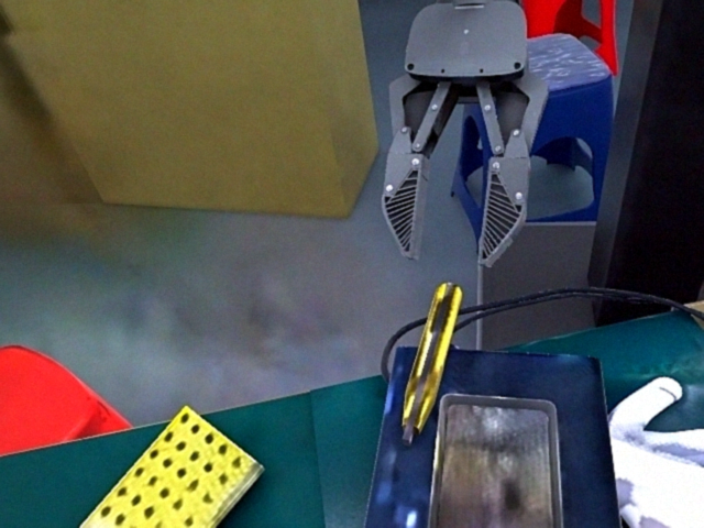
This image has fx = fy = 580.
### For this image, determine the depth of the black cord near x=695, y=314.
46.2 cm

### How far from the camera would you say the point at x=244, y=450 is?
45.5 cm

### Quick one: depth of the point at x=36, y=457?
48.1 cm

